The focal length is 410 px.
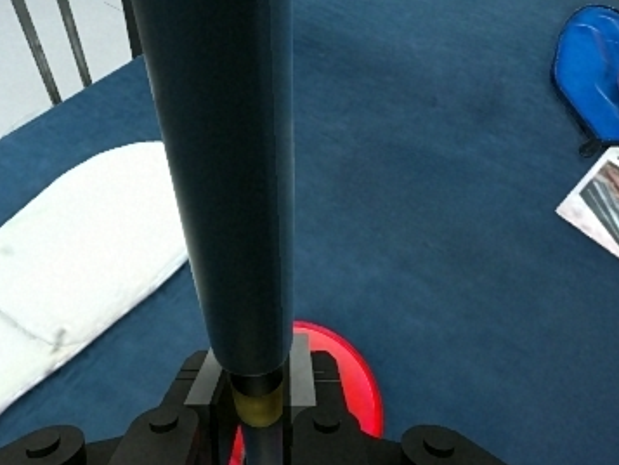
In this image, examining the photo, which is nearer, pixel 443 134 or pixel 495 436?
pixel 495 436

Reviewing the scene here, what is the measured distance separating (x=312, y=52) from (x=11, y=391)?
37.7 centimetres

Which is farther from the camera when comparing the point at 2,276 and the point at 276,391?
the point at 2,276

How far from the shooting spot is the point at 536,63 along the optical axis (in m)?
0.494

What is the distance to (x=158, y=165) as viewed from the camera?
0.948 feet

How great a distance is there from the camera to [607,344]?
288 millimetres

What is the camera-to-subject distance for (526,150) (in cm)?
39.6

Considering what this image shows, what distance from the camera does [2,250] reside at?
230 millimetres

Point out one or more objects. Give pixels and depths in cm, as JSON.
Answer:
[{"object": "blue cloth", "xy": [605, 30], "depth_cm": 56.3}]

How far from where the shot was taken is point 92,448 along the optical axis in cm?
7.2

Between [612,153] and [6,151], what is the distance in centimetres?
52.4

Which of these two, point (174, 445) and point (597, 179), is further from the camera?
point (597, 179)

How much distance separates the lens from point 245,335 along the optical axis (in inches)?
2.70

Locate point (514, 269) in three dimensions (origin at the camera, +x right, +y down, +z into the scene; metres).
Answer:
(0.150, 0.028, 0.310)

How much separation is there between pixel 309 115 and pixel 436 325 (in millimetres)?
208

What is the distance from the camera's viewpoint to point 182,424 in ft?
0.237

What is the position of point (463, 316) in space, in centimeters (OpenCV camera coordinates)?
(10.2, 5.6, 27.9)

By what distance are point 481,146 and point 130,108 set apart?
0.308 meters
